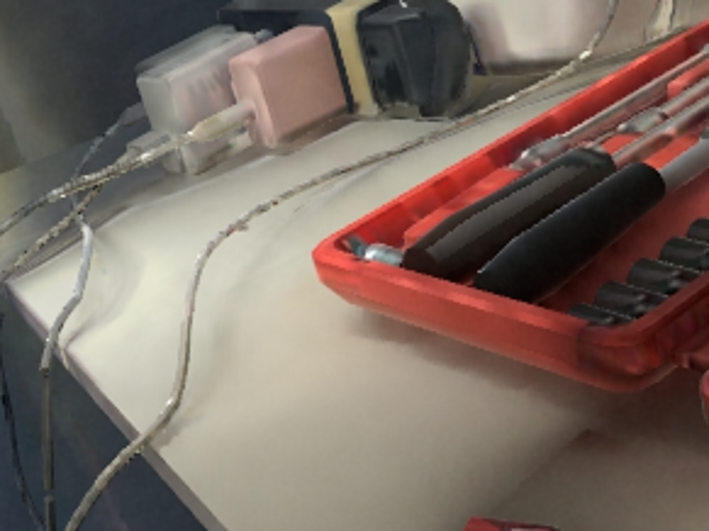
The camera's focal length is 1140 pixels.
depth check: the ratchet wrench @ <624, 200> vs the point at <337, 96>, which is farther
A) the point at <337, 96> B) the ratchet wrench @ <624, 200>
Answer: A) the point at <337, 96>
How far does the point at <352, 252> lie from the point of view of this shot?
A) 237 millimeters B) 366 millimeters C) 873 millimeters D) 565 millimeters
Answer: B) 366 millimeters
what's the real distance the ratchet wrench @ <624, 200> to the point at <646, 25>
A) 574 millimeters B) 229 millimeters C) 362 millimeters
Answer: B) 229 millimeters
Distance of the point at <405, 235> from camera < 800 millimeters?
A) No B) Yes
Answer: B) Yes
